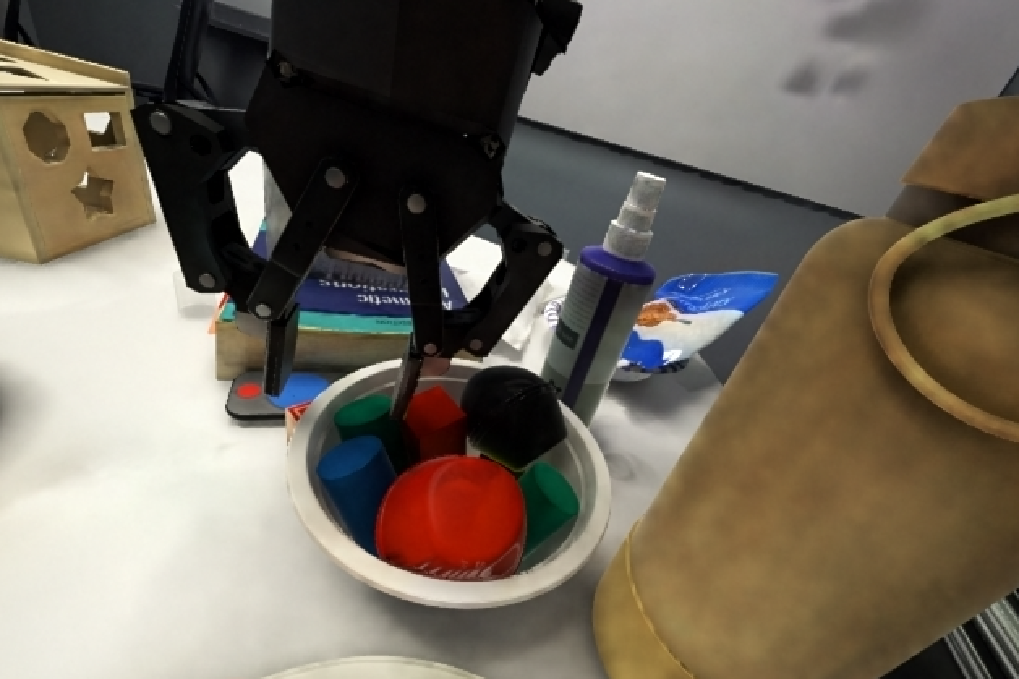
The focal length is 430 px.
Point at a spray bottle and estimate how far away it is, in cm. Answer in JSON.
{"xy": [592, 290], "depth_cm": 26.1}
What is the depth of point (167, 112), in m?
0.122
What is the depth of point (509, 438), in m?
0.213
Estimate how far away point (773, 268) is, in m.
1.511
